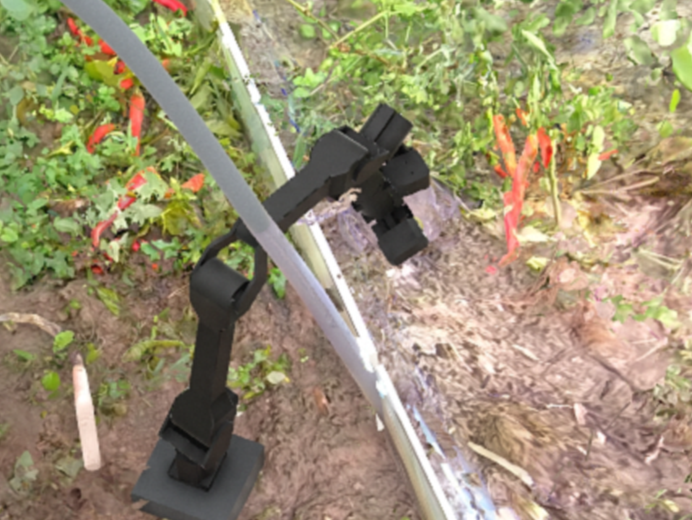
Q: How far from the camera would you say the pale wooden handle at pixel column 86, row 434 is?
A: 4.52 metres.
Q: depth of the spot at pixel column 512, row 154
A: 4.74 metres.
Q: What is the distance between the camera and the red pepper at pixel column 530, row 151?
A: 4.71 metres.
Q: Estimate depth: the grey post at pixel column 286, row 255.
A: 4.03 metres.
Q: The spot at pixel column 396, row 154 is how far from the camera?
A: 4.40 metres.
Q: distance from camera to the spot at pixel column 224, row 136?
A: 4.77 metres.
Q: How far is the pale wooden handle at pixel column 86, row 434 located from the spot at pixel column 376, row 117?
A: 0.63 metres.
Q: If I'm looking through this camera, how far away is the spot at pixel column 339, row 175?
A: 4.23 metres.
